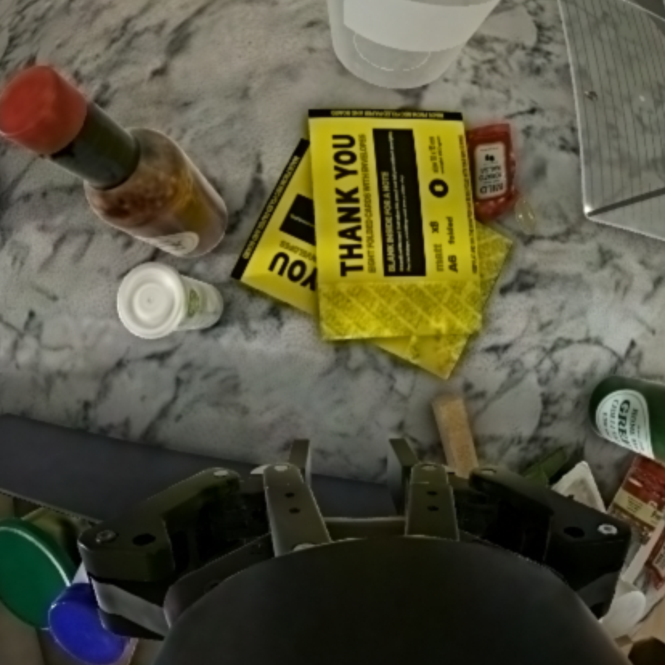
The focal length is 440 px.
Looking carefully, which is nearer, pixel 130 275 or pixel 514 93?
pixel 130 275

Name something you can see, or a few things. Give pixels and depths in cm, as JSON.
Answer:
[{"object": "yellow printed packet", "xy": [418, 195], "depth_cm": 26.7}, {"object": "wooden block", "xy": [455, 428], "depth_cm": 25.0}, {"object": "green bottle", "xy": [617, 402], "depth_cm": 24.1}]

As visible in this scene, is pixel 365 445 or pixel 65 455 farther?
pixel 365 445

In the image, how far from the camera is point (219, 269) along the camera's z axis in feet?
0.889

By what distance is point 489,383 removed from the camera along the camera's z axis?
27.6cm

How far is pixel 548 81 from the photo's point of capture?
0.271m

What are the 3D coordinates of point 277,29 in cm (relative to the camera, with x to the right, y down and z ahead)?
(-3.9, -22.3, 26.7)

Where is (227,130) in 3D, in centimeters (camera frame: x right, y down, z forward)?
(-6.9, -13.7, 26.9)

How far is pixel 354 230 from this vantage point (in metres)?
0.266

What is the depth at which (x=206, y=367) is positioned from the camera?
272mm

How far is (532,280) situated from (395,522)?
22.7cm

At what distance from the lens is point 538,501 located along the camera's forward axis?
103 mm

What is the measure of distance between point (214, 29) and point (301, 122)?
110mm

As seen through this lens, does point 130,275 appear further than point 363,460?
No

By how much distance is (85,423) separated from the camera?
272mm

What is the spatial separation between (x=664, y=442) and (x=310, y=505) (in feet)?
0.702

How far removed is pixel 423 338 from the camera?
0.272 meters

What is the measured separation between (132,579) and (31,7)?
47.0 cm
